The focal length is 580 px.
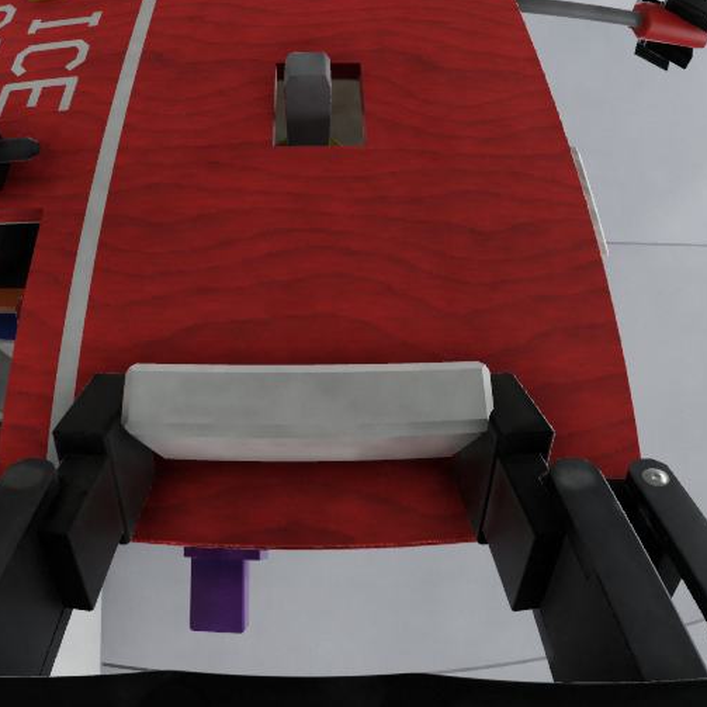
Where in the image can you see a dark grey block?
(305, 125)

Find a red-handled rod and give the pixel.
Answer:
(666, 31)

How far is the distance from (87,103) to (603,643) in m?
0.138

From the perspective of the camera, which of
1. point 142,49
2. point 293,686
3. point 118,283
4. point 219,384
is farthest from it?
point 142,49

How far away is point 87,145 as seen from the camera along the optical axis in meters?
0.112

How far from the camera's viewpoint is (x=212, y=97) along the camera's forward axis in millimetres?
118

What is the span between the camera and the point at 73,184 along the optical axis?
4.25 inches

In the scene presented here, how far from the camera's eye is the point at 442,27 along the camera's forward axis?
0.131 meters

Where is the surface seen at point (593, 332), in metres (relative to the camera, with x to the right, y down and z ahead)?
(0.046, -0.003, 0.105)

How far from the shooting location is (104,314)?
0.326 feet

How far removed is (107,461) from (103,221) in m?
0.057

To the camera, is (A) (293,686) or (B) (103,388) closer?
(A) (293,686)

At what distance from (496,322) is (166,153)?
7.5 centimetres

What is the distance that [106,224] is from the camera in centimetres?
10.5

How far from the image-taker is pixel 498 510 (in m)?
0.072

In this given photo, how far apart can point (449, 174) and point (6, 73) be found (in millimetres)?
114

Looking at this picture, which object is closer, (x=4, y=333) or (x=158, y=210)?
(x=158, y=210)

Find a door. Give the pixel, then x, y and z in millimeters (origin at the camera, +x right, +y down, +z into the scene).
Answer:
(447, 238), at (18, -22, 109)

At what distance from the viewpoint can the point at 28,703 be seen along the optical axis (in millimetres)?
31

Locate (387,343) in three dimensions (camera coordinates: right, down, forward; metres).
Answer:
(0.006, -0.002, 0.101)
